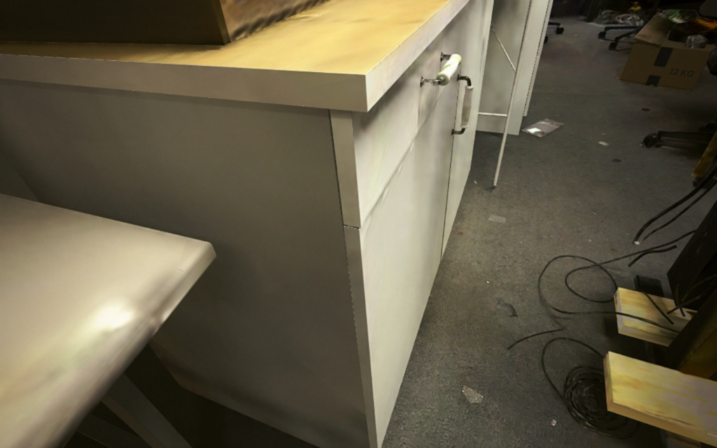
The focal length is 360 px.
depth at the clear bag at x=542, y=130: 207.9 centimetres
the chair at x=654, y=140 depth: 182.2 centimetres
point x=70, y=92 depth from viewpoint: 41.2 centimetres
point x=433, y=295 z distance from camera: 122.0 centimetres
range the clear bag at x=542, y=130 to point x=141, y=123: 215.9 centimetres
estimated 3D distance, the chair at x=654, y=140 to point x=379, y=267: 203.9 centimetres
